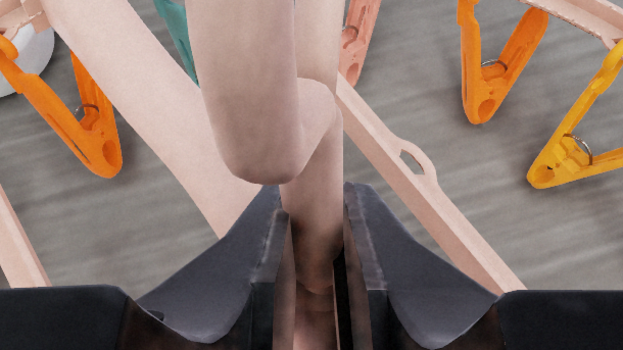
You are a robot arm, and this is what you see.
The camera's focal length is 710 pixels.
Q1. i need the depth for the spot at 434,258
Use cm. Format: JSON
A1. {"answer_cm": 10.0}

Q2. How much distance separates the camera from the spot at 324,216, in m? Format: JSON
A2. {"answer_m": 0.116}

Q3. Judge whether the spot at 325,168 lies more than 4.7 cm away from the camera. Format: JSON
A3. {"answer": true}

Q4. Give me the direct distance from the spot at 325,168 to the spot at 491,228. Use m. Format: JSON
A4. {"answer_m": 0.222}

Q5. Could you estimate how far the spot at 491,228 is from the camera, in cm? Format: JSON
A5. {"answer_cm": 31.1}

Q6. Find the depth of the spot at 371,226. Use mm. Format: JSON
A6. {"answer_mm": 116}

